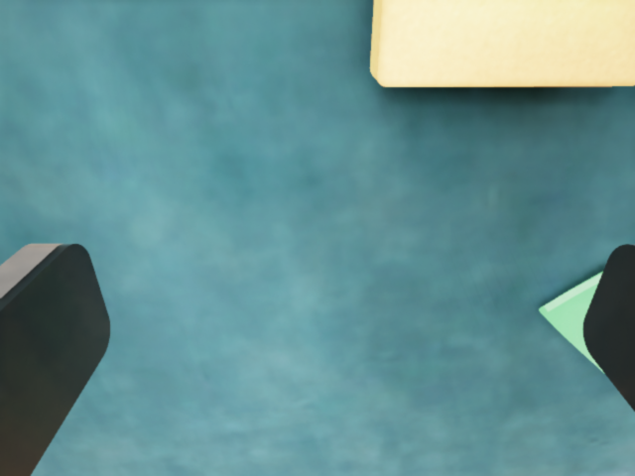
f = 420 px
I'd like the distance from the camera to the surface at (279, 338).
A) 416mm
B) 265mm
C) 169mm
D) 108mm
C

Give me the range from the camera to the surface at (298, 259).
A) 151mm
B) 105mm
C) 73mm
A

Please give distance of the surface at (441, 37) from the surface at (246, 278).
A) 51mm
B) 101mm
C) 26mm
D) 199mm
B

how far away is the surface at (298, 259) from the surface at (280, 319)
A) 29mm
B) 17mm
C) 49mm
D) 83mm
A

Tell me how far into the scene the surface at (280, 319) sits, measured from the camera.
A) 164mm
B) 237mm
A

